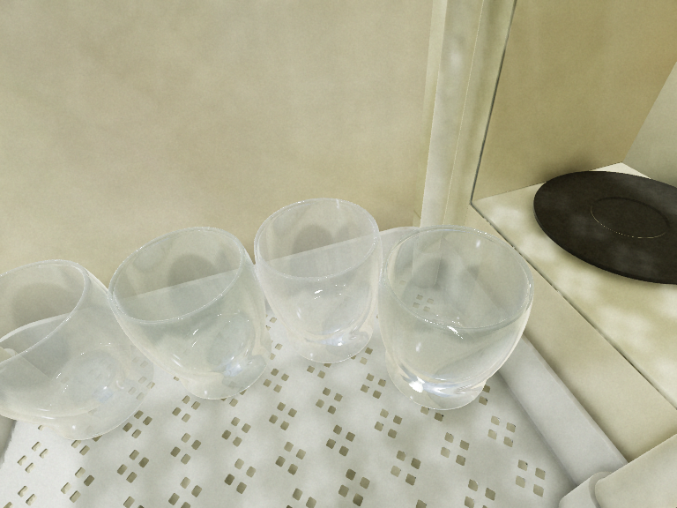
[request] Point [439, 129] from the tumbler near [156, 295], distance?
(1) 8.5 centimeters
(2) 1.8 centimeters
(3) 18.5 centimeters
(4) 3.9 centimeters
[reply] 3
[request] Which is at a greater distance from the camera, the tumbler near [156, 295] or the black coaster near [621, 242]?
(1) the black coaster
(2) the tumbler
[reply] 2
[request] Measured from the camera, is point [92, 221] farther than point [629, 415]?
(1) No
(2) Yes
[reply] 2
[request] Distance from point [619, 206] to the black coaster near [621, 242]?
(1) 3.3 centimeters
(2) 1.7 centimeters
[reply] 1
[request] depth from camera for point [674, 87]
(1) 2.1 centimeters
(2) 19.2 centimeters
(3) 9.1 centimeters
(4) 4.4 centimeters
[reply] 2
[request] What is the direct line distance between point [215, 494] and point [629, 415]?
(1) 19.1 centimeters
(2) 68.6 centimeters
(3) 29.2 centimeters
(4) 44.8 centimeters
[reply] 1
[request] Say the depth of point [379, 491].
(1) 17.5 centimeters
(2) 26.1 centimeters
[reply] 1
[request] What's the camera's distance to point [215, 494]?
(1) 17.9 centimeters
(2) 65.1 centimeters
(3) 27.5 centimeters
(4) 42.3 centimeters
[reply] 1
